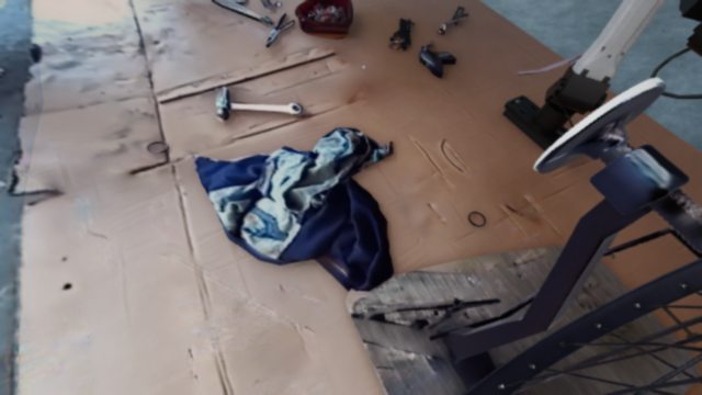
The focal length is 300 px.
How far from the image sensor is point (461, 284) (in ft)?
1.62

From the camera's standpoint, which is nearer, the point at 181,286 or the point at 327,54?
the point at 181,286

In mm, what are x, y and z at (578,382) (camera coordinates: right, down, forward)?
(330, 268, 432)

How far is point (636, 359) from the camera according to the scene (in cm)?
45.5

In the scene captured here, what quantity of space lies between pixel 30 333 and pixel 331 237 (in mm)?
447

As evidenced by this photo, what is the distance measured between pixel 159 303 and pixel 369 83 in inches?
25.72

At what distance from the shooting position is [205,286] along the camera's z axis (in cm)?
47.5

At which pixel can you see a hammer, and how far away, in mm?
[223, 100], 660 mm

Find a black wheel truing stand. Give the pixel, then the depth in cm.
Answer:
[468, 348], 37.9 cm

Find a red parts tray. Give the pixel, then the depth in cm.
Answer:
[324, 26], 83.5 cm

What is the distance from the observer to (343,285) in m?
0.49

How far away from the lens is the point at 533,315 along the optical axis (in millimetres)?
255

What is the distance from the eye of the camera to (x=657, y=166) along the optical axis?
0.15m

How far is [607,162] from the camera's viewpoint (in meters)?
0.17

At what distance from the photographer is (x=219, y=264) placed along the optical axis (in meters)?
0.49

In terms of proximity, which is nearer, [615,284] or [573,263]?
[573,263]

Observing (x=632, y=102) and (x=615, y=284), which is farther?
(x=615, y=284)

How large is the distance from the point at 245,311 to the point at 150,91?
571 mm

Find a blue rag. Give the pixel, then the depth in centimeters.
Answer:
[339,227], 49.7 centimeters

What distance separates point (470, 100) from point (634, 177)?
27.01 inches

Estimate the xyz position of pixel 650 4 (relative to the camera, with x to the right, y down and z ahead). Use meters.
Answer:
(0.485, -0.311, 0.481)
